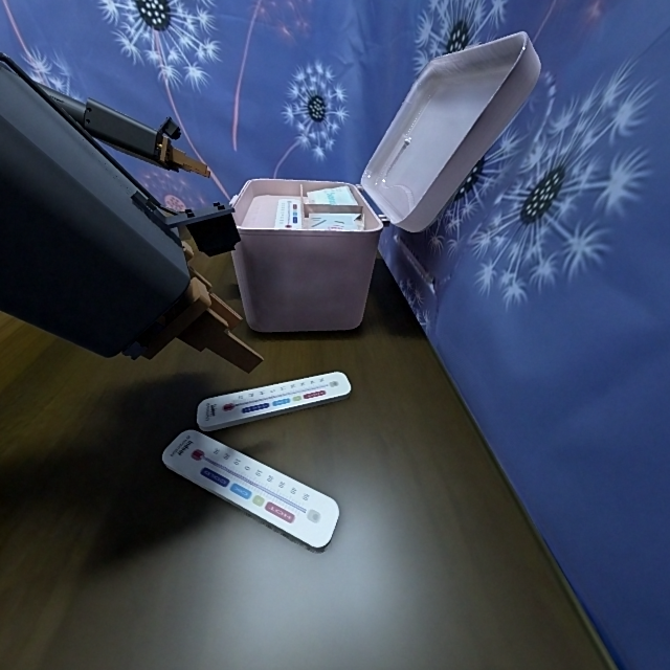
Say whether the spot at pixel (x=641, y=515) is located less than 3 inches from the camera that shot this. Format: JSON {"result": false}
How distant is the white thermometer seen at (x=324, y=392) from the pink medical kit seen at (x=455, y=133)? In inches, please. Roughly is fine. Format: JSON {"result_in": 12}
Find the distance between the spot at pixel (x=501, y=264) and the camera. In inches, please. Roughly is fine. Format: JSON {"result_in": 9}
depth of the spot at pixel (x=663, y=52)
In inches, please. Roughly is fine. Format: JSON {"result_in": 5}
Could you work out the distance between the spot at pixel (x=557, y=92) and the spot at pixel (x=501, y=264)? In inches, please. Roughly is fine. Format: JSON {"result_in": 5}
